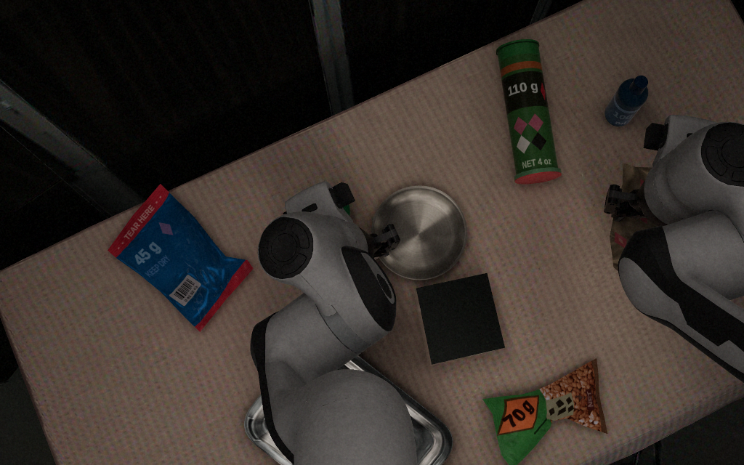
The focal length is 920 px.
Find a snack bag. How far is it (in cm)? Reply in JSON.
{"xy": [524, 411], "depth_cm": 129.9}
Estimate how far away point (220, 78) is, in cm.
154.4
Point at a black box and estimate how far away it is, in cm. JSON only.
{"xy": [446, 317], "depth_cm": 127.6}
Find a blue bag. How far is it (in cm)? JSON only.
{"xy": [160, 246], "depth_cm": 135.1}
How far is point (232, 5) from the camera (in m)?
1.324
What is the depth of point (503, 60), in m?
1.375
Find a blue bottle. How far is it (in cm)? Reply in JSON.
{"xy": [631, 103], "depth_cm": 130.4}
